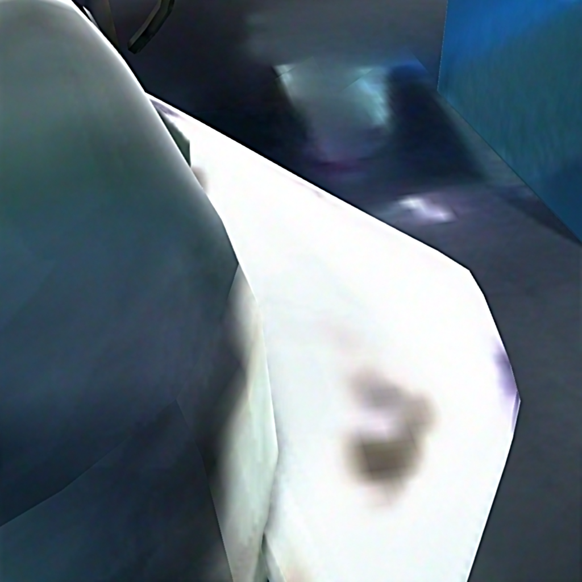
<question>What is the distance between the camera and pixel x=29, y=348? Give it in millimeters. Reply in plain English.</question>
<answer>Roughly 101 millimeters.</answer>
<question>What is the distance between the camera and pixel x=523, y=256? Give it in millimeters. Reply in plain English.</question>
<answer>Roughly 963 millimeters.</answer>
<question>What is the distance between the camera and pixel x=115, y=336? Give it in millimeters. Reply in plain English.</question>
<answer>Roughly 104 millimeters.</answer>
